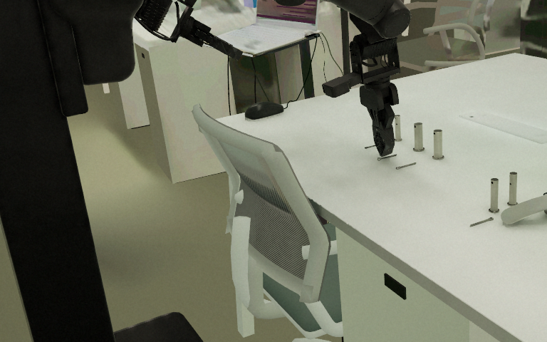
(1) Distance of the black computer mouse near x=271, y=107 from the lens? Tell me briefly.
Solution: About 2.0 metres from the camera.
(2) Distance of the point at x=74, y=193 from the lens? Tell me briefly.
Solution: About 1.4 metres from the camera.
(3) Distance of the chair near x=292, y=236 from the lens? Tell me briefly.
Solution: About 1.5 metres from the camera.
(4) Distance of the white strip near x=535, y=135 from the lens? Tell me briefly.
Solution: About 1.6 metres from the camera.
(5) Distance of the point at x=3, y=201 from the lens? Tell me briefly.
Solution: About 1.3 metres from the camera.
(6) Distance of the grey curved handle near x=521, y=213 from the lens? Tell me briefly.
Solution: About 1.2 metres from the camera.
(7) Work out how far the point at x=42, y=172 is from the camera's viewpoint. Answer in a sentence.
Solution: Its depth is about 1.3 metres.
